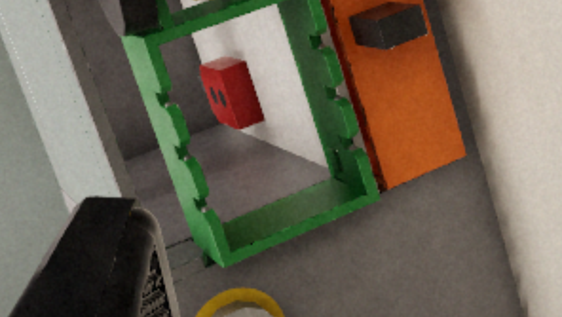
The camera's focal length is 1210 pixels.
1. Work out how far the red rectangular block at x=243, y=105 is from the camera's viewpoint. I need it in centimetres.
49.5 centimetres
2. Work out how far the spot at pixel x=80, y=63 is from the camera's viewpoint. I need it in centimetres.
37.6 centimetres
3. Work out how far the spot at pixel x=321, y=287 is from the camera's viewpoint. I need it in centimetres.
41.5 centimetres
4. Work out how far the spot at pixel x=84, y=249 is from the camera's viewpoint. I need it in centimetres.
9.7 centimetres
5. Work out how far the spot at pixel x=521, y=80 is from the camera's viewpoint. I need it in centimetres.
38.3 centimetres
6. Work out how far the spot at pixel x=557, y=152 is from the camera's viewpoint. I need it in centimetres.
37.9 centimetres
